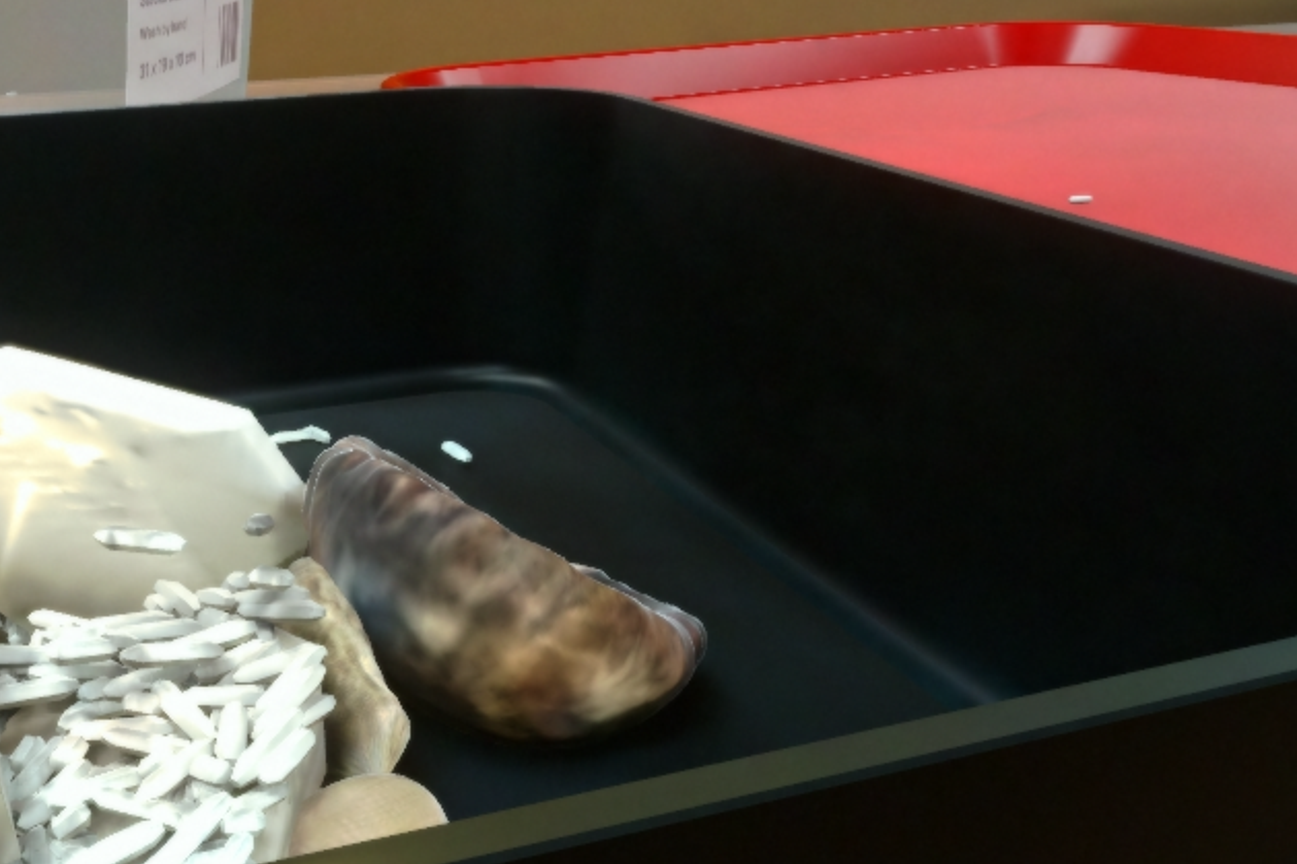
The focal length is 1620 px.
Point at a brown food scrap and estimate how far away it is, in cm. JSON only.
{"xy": [522, 609], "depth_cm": 13.0}
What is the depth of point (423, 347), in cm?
23.7
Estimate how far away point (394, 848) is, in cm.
5.0
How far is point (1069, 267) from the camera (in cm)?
13.6
